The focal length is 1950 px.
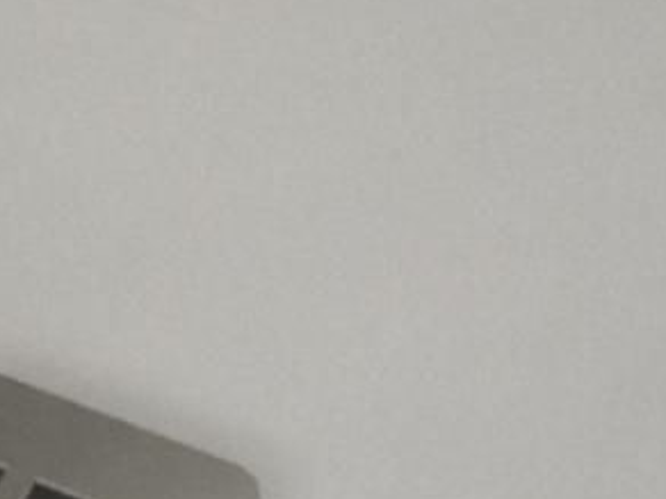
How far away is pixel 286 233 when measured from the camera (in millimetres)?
195

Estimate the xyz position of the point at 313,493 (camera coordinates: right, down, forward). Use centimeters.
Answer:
(-0.2, 2.2, 17.6)

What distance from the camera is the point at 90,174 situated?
198 mm

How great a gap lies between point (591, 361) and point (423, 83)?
3.9cm

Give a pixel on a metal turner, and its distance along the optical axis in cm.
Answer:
(51, 431), 17.0 cm

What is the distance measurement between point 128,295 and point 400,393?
0.092 feet

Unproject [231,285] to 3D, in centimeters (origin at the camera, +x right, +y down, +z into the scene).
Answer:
(-1.0, 0.4, 19.1)

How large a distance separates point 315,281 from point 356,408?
1.6 centimetres

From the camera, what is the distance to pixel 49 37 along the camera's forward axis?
0.210 meters

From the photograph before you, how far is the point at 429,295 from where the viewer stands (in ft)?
0.629

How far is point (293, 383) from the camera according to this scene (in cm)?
18.4

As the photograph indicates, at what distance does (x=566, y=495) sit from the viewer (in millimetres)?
178

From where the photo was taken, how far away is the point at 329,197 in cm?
19.9

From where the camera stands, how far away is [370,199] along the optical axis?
19.9 cm
